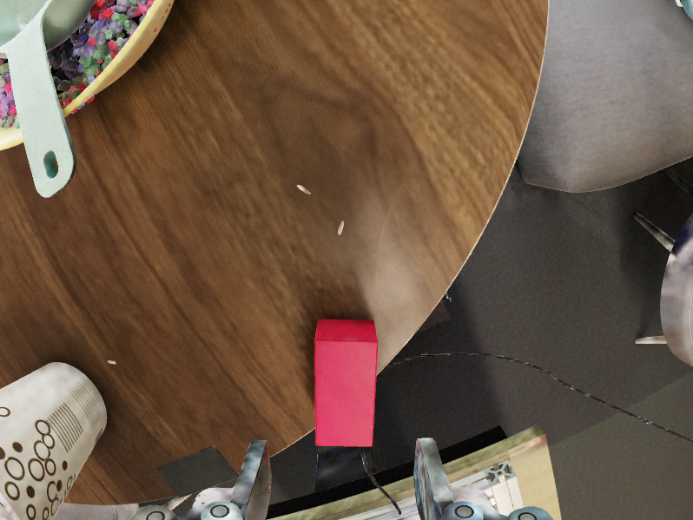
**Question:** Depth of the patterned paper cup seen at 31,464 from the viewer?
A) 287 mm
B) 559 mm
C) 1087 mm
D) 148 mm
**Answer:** D) 148 mm

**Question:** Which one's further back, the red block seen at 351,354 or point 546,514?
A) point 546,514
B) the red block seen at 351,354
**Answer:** B) the red block seen at 351,354

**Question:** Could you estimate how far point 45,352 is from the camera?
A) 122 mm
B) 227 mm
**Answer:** B) 227 mm

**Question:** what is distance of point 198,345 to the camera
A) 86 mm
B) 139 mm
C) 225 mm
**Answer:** C) 225 mm

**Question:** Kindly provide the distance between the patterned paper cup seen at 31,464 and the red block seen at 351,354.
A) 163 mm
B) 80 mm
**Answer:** A) 163 mm

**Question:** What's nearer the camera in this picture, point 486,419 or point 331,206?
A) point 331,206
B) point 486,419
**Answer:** A) point 331,206

